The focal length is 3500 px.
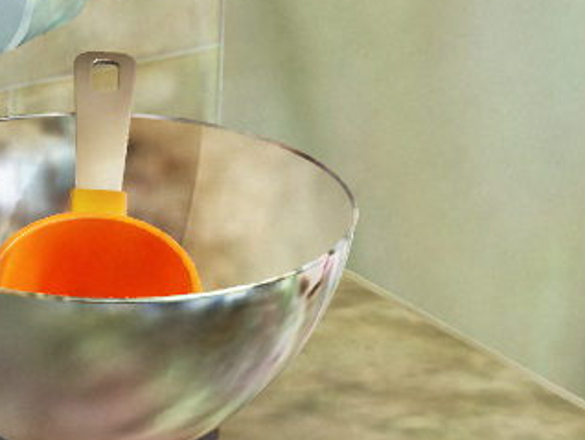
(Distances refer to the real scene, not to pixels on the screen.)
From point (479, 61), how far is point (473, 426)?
22.5 centimetres

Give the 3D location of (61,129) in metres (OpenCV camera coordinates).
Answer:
(-0.059, -0.023, 0.894)

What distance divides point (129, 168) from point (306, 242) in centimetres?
5.6

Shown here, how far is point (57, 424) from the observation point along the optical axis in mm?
812

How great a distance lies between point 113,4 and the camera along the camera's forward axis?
0.96 m

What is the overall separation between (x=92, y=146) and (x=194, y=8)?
110mm

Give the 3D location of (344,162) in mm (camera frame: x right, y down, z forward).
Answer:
(16, -17, 1054)

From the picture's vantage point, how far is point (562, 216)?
1118 millimetres

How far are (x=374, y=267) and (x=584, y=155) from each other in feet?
0.28

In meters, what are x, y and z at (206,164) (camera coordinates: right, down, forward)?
(-0.022, -0.014, 0.892)

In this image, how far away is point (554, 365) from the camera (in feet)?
3.73

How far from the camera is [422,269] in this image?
1088mm

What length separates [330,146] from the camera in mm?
1048

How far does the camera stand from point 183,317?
0.79 meters

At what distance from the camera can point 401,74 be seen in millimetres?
1056

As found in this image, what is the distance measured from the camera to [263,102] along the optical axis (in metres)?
1.03

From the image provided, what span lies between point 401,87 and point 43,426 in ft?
0.90

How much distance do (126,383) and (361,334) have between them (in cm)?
13.6
